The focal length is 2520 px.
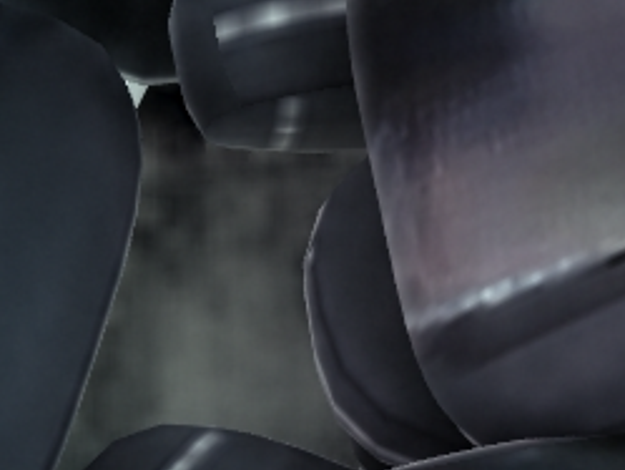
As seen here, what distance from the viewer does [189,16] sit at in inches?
18.82

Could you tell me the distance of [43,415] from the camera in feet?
1.47

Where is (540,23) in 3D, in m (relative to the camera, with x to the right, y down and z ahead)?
(0.037, -0.035, 0.412)

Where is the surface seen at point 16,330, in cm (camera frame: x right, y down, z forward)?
(-5.3, 1.7, 45.7)

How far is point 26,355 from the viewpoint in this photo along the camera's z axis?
455mm

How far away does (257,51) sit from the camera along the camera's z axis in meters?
0.47

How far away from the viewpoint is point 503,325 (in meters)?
0.40

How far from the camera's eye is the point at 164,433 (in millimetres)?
474

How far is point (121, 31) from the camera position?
20.93 inches

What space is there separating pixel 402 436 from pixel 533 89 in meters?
0.07

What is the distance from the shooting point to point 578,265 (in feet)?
1.30

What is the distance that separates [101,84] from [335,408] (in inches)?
3.50

